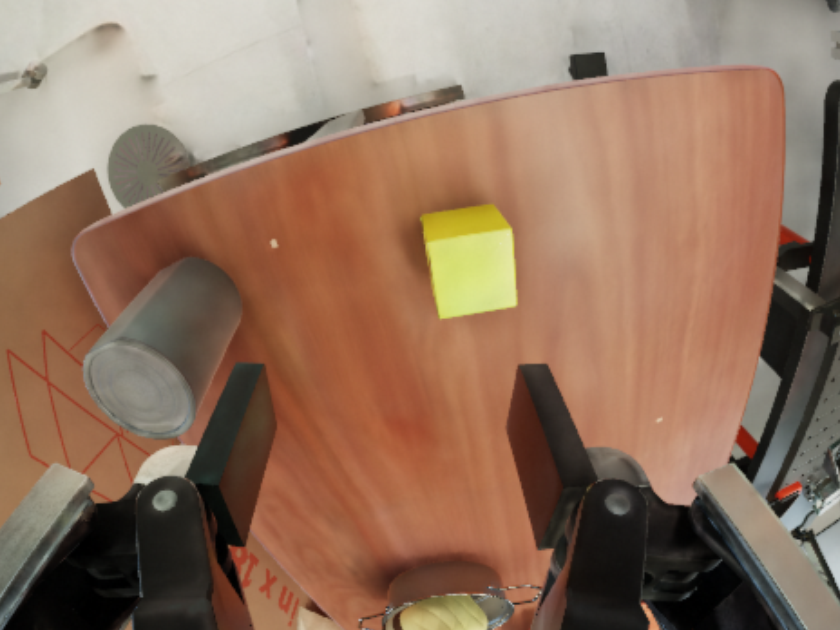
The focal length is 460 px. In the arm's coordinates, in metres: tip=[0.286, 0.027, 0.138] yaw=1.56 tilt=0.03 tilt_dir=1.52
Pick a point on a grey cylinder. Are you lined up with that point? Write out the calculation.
Grey cylinder: pixel (169, 343)
Going straight down, the gripper lands at: (388, 257)
Offset right in the image ≈ -0.070 m
Offset up in the image ≈ -0.003 m
Image right, in the arm's axes = (cos(yaw), sin(yaw)) = (cos(1.56), sin(1.56)) = (0.011, 1.000)
Image up, in the arm's axes = (-sin(yaw), cos(yaw)) = (-1.000, 0.011)
Move = offset right × image right + offset up × image up = -0.070 × (0.011, 1.000) + (-0.003) × (-1.000, 0.011) = (0.002, -0.070) m
Target = tip + move = (0.286, 0.027) + (0.002, -0.070) = (0.288, -0.043) m
Length of the move = √(0.002² + (-0.070)²) = 0.070 m
Lined up (within 0.02 m)? 0.070 ≥ 0.02, so no
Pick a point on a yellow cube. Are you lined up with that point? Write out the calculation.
Yellow cube: pixel (469, 267)
Going straight down, the gripper lands at: (388, 257)
Offset right in the image ≈ 0.027 m
Offset up in the image ≈ 0.008 m (measured parallel to the ground, though from here the point appears below the landing spot)
Image right, in the arm's axes = (cos(yaw), sin(yaw)) = (cos(1.56), sin(1.56)) = (0.011, 1.000)
Image up, in the arm's axes = (-sin(yaw), cos(yaw)) = (-1.000, 0.011)
Move = offset right × image right + offset up × image up = 0.027 × (0.011, 1.000) + 0.008 × (-1.000, 0.011) = (-0.008, 0.027) m
Target = tip + move = (0.286, 0.027) + (-0.008, 0.027) = (0.278, 0.054) m
Length of the move = √((-0.008)² + 0.027²) = 0.028 m
Lined up (within 0.02 m)? 0.028 ≥ 0.02, so no
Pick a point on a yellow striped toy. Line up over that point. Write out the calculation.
Yellow striped toy: pixel (451, 623)
Going straight down, the gripper lands at: (388, 257)
Offset right in the image ≈ 0.039 m
Offset up in the image ≈ -0.245 m
Image right, in the arm's axes = (cos(yaw), sin(yaw)) = (cos(1.56), sin(1.56)) = (0.011, 1.000)
Image up, in the arm's axes = (-sin(yaw), cos(yaw)) = (-1.000, 0.011)
Move = offset right × image right + offset up × image up = 0.039 × (0.011, 1.000) + (-0.245) × (-1.000, 0.011) = (0.245, 0.036) m
Target = tip + move = (0.286, 0.027) + (0.245, 0.036) = (0.531, 0.063) m
Length of the move = √(0.245² + 0.036²) = 0.248 m
Lined up before moving (within 0.02 m)? 0.248 ≥ 0.02, so no
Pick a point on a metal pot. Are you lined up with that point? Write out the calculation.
Metal pot: pixel (420, 580)
Going straight down, the gripper lands at: (388, 257)
Offset right in the image ≈ 0.019 m
Offset up in the image ≈ -0.233 m
Image right, in the arm's axes = (cos(yaw), sin(yaw)) = (cos(1.56), sin(1.56)) = (0.011, 1.000)
Image up, in the arm's axes = (-sin(yaw), cos(yaw)) = (-1.000, 0.011)
Move = offset right × image right + offset up × image up = 0.019 × (0.011, 1.000) + (-0.233) × (-1.000, 0.011) = (0.233, 0.016) m
Target = tip + move = (0.286, 0.027) + (0.233, 0.016) = (0.519, 0.043) m
Length of the move = √(0.233² + 0.016²) = 0.234 m
Lined up (within 0.02 m)? 0.234 ≥ 0.02, so no
